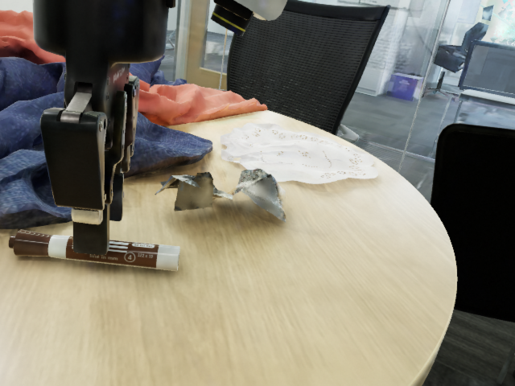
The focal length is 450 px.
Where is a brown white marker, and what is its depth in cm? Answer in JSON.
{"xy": [157, 254], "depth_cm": 32.5}
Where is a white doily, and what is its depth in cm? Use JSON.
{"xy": [279, 170], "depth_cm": 55.3}
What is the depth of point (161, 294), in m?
0.308
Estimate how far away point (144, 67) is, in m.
0.779
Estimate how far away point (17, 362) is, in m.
0.240
